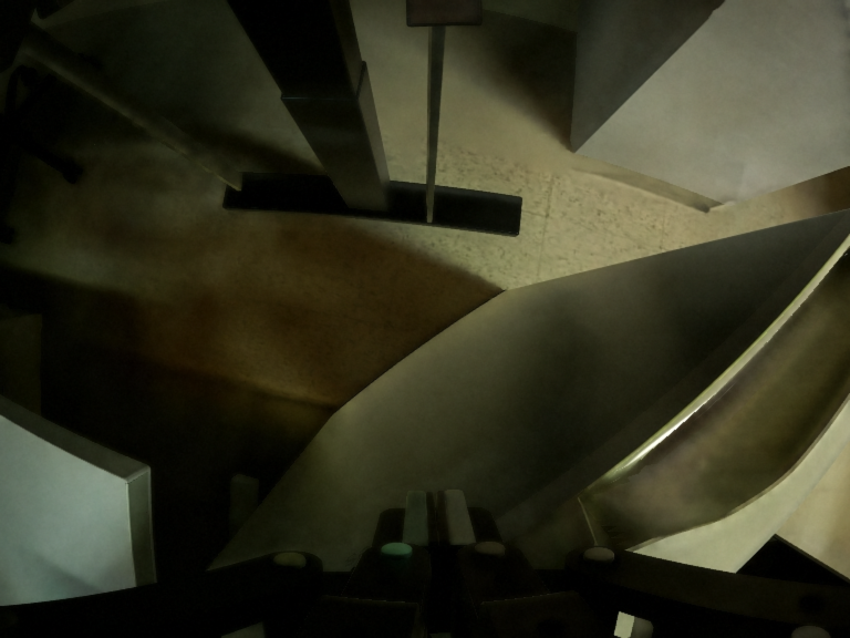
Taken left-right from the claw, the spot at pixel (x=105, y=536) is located 218mm left.
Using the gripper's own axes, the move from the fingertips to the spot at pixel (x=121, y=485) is 191mm left, 38mm down and 99mm forward.
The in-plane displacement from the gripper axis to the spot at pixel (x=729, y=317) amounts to 106mm right and 59mm up.
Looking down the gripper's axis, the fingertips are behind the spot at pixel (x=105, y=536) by 103mm.
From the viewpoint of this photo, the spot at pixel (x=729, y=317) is 125mm away.
